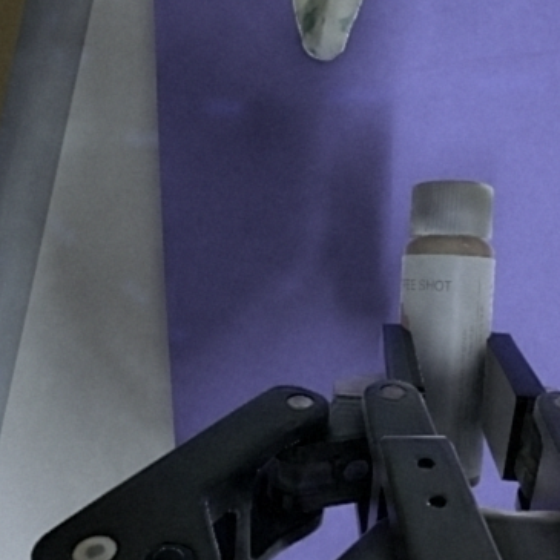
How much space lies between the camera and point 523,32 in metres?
0.255

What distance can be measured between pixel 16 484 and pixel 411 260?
7.60 inches

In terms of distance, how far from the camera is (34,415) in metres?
0.263

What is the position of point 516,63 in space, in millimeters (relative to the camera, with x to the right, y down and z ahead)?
(96, -87, 255)

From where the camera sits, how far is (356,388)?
13.4cm

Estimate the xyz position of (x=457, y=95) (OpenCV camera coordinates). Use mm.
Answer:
(72, -74, 255)

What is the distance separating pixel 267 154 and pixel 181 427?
0.375ft

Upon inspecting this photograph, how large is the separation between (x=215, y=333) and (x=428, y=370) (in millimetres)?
119

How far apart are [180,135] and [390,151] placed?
8.4 centimetres

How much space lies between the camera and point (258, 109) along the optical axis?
261 mm

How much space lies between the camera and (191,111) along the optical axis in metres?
0.262

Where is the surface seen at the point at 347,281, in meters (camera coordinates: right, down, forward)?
(0.028, 0.001, 0.254)

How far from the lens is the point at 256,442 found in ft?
0.342

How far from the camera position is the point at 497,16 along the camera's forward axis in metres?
0.256

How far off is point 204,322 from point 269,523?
14.3 cm

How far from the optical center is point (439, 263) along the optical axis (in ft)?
0.505

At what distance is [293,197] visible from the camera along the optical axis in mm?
258
